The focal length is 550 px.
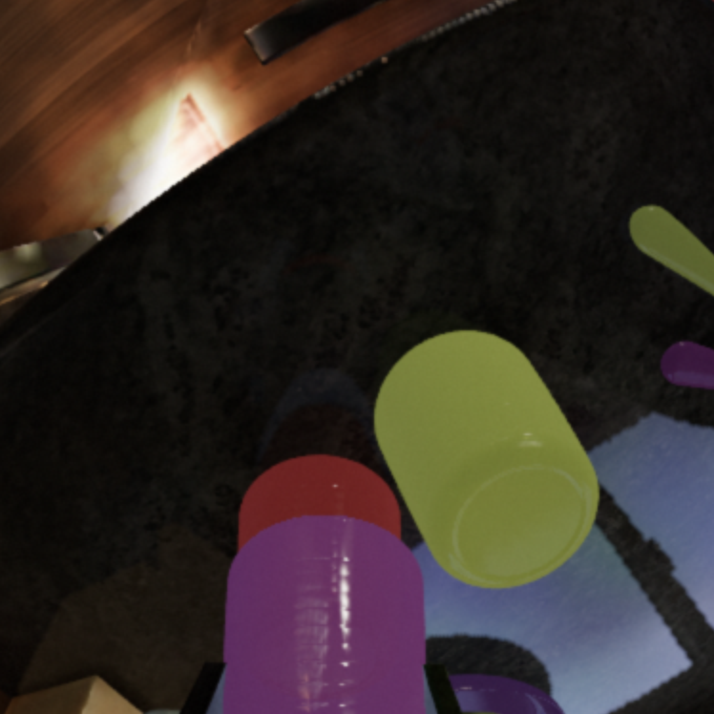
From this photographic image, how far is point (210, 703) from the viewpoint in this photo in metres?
0.124

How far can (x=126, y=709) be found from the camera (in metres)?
0.276

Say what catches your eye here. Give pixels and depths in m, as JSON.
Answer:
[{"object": "green cup", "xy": [464, 413], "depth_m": 0.169}, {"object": "purple plastic knife", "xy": [697, 357], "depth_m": 0.226}, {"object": "green plastic knife", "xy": [711, 275], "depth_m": 0.212}]

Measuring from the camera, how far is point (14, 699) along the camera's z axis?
11.10 inches

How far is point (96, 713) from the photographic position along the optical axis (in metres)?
0.252

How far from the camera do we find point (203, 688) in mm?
132

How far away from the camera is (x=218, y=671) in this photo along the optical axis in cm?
14.2
